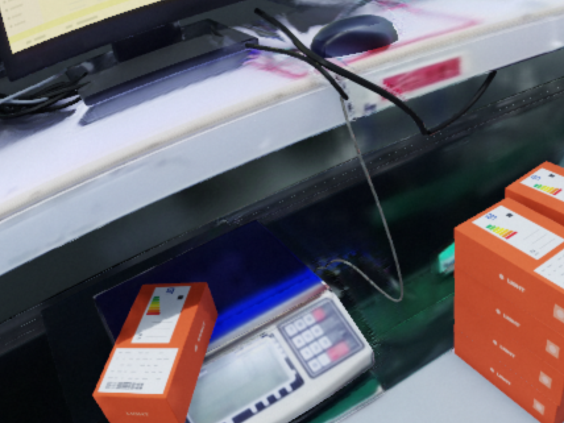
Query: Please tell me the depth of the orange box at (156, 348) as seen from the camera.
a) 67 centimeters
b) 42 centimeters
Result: a)
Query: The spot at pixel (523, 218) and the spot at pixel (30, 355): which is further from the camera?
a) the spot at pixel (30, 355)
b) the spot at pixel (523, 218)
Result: a)
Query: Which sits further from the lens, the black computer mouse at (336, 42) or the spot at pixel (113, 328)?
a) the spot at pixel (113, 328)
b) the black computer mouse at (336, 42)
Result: a)
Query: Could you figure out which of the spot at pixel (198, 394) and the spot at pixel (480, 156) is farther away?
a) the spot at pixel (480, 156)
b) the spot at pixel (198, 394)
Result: a)
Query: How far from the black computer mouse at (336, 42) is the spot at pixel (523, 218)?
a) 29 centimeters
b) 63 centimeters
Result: a)
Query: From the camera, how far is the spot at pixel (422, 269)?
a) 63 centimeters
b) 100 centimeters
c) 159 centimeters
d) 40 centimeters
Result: b)
